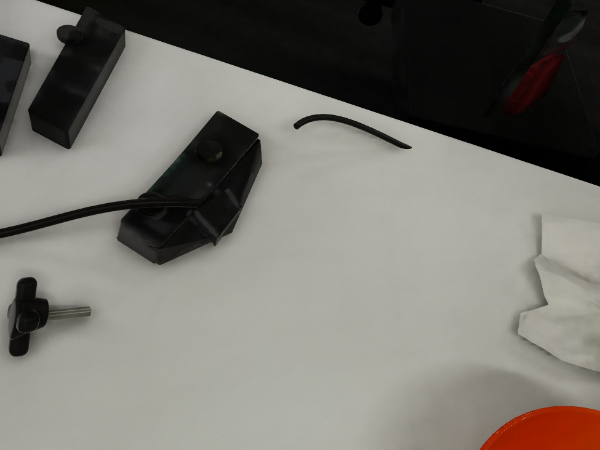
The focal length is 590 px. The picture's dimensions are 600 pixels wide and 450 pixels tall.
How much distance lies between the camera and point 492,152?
0.537m

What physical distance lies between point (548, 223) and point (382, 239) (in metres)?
0.147

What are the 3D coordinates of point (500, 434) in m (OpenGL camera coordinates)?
(0.103, -0.108, -0.302)

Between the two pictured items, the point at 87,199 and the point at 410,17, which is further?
the point at 410,17

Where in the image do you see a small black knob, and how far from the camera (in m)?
(25, 309), 0.325 m

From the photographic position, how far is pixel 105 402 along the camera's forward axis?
331 mm

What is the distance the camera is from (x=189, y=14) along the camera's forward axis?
179.9 centimetres

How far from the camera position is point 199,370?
1.161 feet

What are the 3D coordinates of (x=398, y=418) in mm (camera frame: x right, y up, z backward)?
(61, -121, -366)

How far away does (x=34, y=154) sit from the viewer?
16.43 inches

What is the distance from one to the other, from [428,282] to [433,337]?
44mm

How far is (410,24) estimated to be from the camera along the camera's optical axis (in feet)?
4.507

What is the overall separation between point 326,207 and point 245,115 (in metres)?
0.109

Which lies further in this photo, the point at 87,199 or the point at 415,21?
the point at 415,21

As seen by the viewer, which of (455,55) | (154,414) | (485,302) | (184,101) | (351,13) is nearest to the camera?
(154,414)

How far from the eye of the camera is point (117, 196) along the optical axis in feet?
1.356

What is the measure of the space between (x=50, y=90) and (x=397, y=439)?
0.339 m

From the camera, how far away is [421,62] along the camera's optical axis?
1.298 meters
